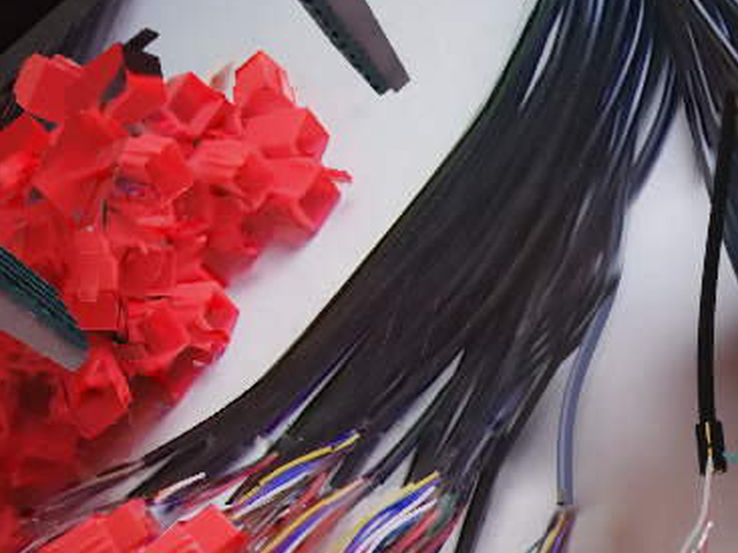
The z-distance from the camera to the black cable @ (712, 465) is 506 mm.
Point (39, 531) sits 631 mm from the camera.
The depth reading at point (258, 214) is 659 mm.
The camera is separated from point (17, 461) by 615 mm.
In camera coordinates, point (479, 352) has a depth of 580 mm.
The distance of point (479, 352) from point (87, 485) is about 143 mm.
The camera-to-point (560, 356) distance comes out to 573 mm.
